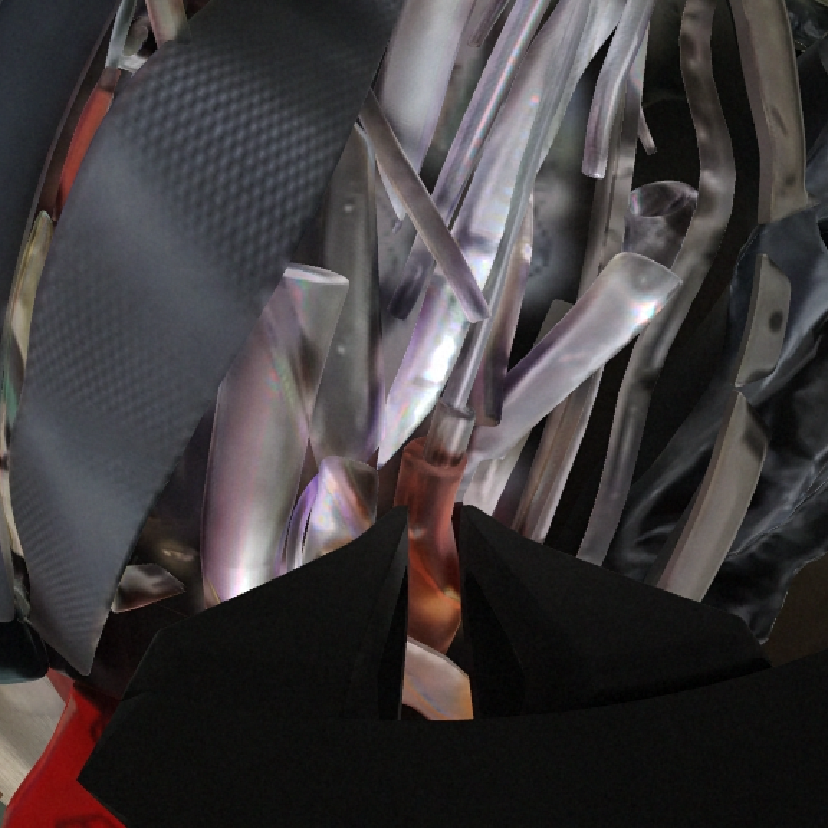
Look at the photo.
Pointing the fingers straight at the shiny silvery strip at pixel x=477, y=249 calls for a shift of 0.9 centimetres right and 6.2 centimetres up.
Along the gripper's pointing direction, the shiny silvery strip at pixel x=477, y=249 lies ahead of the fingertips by 1.4 centimetres.
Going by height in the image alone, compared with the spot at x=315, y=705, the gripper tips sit higher.
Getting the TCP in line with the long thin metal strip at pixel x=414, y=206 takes 0.5 centimetres left and 7.1 centimetres up.
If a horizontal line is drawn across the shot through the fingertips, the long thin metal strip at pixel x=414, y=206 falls above it.
